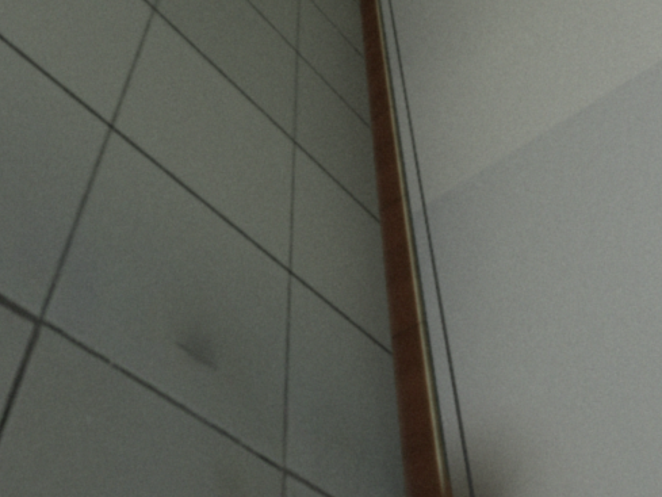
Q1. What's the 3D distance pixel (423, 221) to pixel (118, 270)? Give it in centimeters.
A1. 65.8 cm

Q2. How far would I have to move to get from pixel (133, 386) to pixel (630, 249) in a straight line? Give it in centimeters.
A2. 63.4 cm

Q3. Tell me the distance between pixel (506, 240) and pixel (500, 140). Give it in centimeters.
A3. 23.1 cm

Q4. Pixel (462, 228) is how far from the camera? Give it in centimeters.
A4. 120.2 cm

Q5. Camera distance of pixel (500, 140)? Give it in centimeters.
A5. 127.1 cm

